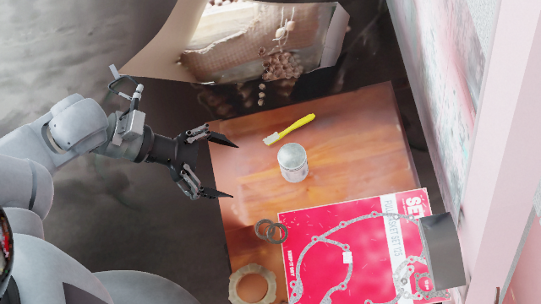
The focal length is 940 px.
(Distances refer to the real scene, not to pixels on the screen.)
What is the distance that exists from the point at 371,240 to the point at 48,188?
710 millimetres

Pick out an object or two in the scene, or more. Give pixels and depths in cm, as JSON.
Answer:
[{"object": "clutch friction plate", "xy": [234, 298], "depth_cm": 180.2}, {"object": "yellow handled brush", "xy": [275, 136], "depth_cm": 192.9}, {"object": "cylinder", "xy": [297, 158], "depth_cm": 183.8}, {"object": "low wooden table", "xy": [344, 128], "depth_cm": 193.4}, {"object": "black oil seal", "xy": [276, 241], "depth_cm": 182.7}]

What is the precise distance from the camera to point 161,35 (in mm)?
1912

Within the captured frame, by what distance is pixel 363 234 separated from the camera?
1827 millimetres

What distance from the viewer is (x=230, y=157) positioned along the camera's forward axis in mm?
1936

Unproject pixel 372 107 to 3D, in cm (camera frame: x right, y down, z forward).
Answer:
(21.1, -9.2, 194.7)

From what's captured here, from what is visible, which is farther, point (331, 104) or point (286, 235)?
point (331, 104)

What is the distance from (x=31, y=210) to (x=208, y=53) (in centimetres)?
66.3

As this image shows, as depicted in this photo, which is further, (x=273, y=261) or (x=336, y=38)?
(x=336, y=38)

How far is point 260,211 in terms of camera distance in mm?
1877

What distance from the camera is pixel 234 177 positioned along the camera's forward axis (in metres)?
1.915

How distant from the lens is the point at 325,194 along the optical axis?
1.876 m

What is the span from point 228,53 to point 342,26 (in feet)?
1.312

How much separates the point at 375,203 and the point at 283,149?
211mm

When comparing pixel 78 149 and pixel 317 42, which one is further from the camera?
pixel 317 42

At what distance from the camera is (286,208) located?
6.147 feet

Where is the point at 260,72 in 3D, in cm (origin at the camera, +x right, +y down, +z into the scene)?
(-2.0, -16.6, 195.4)

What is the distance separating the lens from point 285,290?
180.2cm
